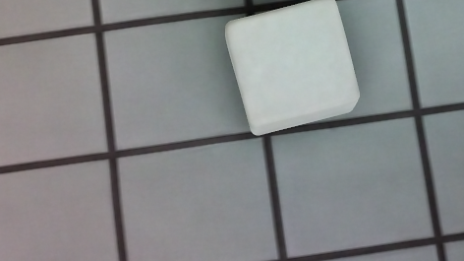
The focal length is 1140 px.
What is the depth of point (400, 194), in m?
0.346
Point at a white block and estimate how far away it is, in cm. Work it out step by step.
Pixel: (269, 47)
Edges: (278, 9), (307, 122)
Apparent size = √((307 - 278)² + (122 - 9)²) = 117 px
Real size ≈ 3.6 cm
Distance from the camera = focal length × real size / apparent size = 1140 × 3.6 / 117 = 35.1 cm
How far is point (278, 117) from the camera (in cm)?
32.3
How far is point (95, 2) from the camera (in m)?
0.354
